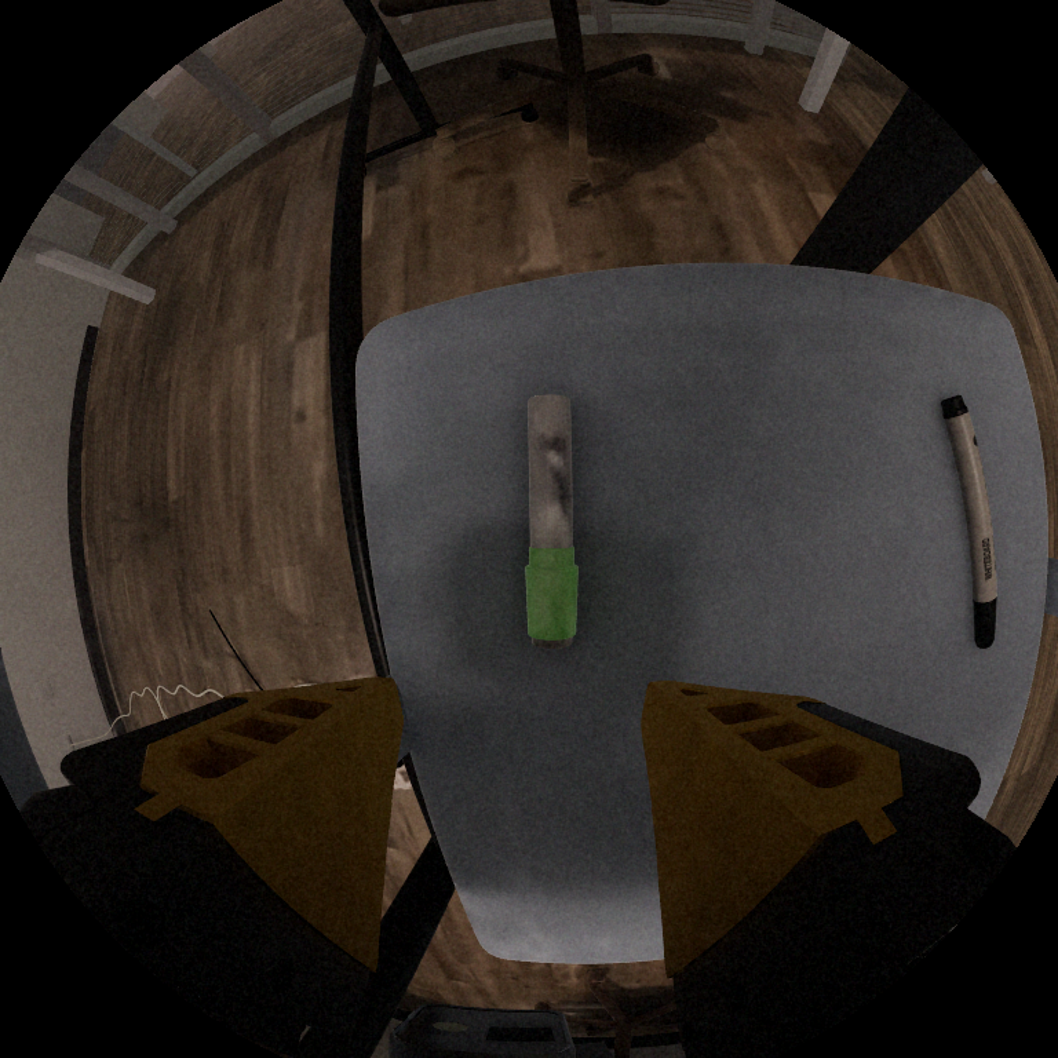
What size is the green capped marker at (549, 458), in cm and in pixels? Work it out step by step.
Actual size ≈ 5.8 cm
Endpoints: (549, 394), (551, 548)
Size in pixels = √((551 − 549)² + (548 − 394)²) = 154 px
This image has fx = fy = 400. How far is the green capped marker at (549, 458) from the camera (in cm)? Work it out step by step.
Depth = focal length × actual size ÷ size in pixels = 400 × 5.8 ÷ 154 = 15.1 cm
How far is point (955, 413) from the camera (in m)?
0.113
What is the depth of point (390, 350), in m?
0.172
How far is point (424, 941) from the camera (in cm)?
16.2
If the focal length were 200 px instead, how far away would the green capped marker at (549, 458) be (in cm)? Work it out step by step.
Depth = focal length × actual size ÷ size in pixels = 200 × 5.8 ÷ 154 = 7.5 cm
